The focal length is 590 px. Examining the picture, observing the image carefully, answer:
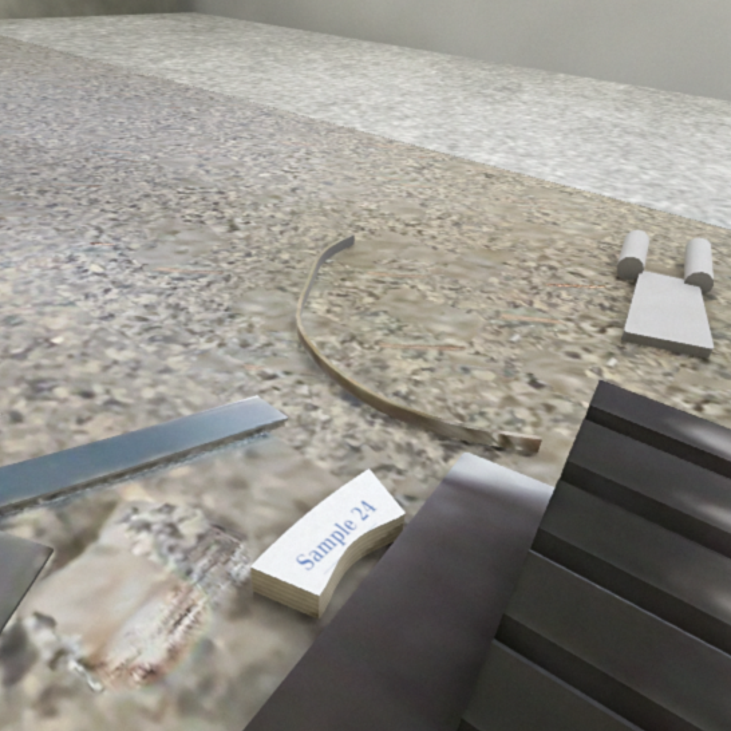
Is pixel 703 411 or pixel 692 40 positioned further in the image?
pixel 692 40

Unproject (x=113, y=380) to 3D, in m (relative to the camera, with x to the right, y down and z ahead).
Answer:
(-0.113, 0.007, 0.264)

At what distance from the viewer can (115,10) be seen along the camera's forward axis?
144.6 centimetres

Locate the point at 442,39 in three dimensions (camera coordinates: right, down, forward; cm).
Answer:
(15.3, -64.9, 115.4)

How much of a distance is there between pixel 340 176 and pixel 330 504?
38.0 centimetres

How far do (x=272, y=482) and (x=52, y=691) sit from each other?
0.089 metres

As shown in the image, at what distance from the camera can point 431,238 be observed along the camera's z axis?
1.348 ft

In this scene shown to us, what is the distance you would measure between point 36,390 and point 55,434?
33mm

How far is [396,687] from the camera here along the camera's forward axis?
150 millimetres

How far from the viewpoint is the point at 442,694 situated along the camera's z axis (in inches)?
5.86

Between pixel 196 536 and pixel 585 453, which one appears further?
pixel 196 536

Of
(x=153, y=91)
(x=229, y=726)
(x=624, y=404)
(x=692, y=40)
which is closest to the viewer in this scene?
(x=229, y=726)

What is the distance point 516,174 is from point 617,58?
0.620m

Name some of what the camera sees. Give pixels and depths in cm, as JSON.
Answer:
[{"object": "curved tan strip", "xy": [453, 427], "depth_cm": 24.1}, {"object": "white block", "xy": [354, 522], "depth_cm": 19.1}, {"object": "short blue-grey metal strip", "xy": [19, 478], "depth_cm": 21.1}]

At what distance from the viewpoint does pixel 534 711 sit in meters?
0.110

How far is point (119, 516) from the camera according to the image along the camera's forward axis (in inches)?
8.04

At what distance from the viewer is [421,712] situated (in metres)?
0.145

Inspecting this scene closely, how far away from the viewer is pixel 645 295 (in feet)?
1.129
